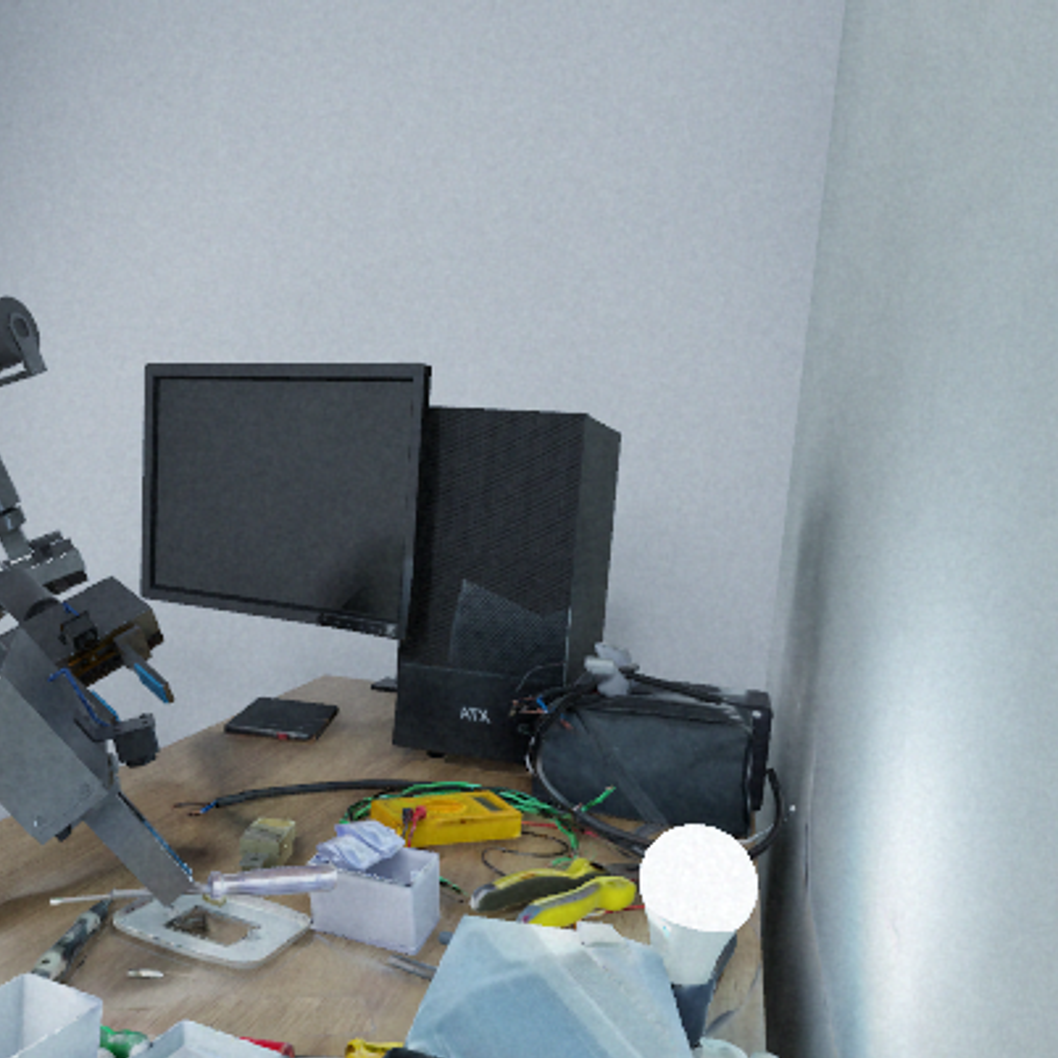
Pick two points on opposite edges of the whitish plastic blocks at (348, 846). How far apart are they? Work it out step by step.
Physical span: about 6.4 cm
Edges: (316, 846), (402, 846)
Span in pixels = 402 - 316 = 86 px
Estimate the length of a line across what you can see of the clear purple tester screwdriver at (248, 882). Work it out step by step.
Physical span: about 9.1 cm
Edges: (189, 887), (336, 877)
Span in pixels = sqrt((336 - 189)^2 + (887 - 877)^2) = 147 px
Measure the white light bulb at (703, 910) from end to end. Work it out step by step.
Physical span: about 7.6 cm
Edges: (687, 826), (714, 965)
Span in pixels = sqrt((714 - 687)^2 + (965 - 826)^2) = 142 px
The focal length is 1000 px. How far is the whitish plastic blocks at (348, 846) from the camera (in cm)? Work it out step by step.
Distance from the camera = focal length * physical span / span in pixels = 1000 * 6.4 / 86 = 74.4 cm
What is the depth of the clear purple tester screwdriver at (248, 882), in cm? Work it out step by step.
Distance from the camera = focal length * physical span / span in pixels = 1000 * 9.1 / 147 = 61.9 cm
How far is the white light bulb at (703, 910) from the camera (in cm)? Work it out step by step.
Distance from the camera = focal length * physical span / span in pixels = 1000 * 7.6 / 142 = 53.5 cm
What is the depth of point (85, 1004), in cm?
43.8
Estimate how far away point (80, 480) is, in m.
2.421
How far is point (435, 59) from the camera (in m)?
2.038
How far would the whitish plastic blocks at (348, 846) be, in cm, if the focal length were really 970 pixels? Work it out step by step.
Distance from the camera = focal length * physical span / span in pixels = 970 * 6.4 / 86 = 72.2 cm
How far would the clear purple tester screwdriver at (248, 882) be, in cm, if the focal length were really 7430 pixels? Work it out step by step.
Distance from the camera = focal length * physical span / span in pixels = 7430 * 9.1 / 147 = 460.0 cm
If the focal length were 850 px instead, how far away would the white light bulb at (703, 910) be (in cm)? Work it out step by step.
Distance from the camera = focal length * physical span / span in pixels = 850 * 7.6 / 142 = 45.5 cm
